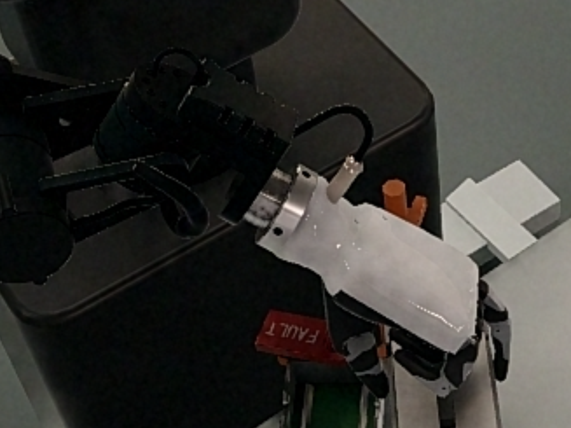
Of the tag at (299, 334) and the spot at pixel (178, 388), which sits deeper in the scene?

spot at pixel (178, 388)

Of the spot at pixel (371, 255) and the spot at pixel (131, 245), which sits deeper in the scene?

spot at pixel (131, 245)

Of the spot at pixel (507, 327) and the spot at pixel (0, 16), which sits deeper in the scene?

spot at pixel (0, 16)

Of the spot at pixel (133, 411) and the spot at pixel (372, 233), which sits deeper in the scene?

spot at pixel (133, 411)

